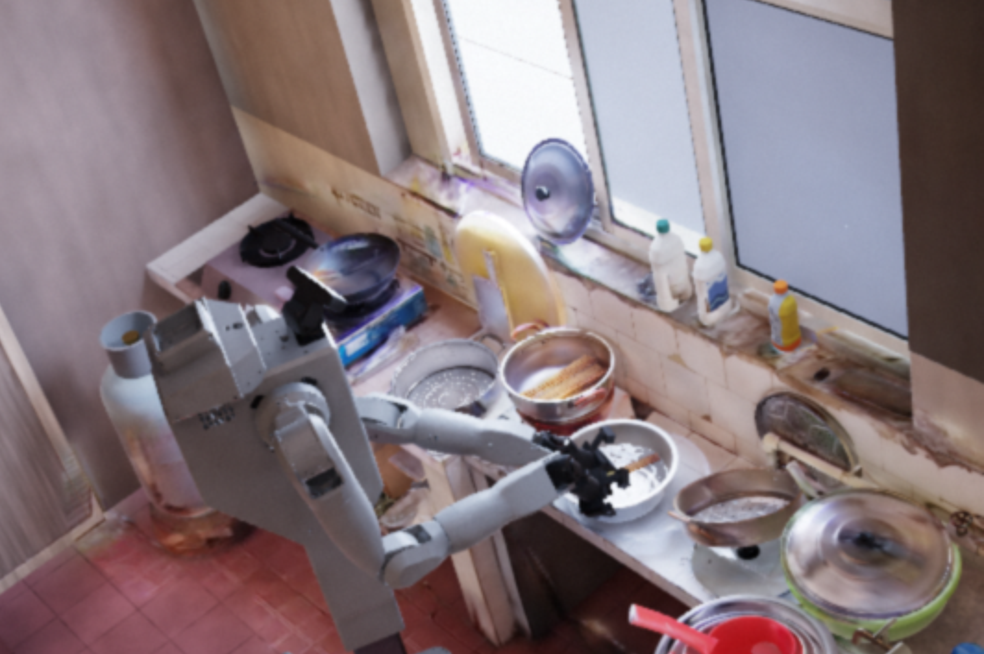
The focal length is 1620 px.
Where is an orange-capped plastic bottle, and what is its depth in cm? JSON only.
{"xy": [787, 339], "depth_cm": 368.8}
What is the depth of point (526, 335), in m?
4.477
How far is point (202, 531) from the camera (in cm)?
529.9
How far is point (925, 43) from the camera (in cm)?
277.9
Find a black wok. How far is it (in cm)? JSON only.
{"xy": [367, 259], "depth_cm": 475.8}
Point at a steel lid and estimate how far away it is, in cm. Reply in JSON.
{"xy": [859, 527], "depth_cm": 342.1}
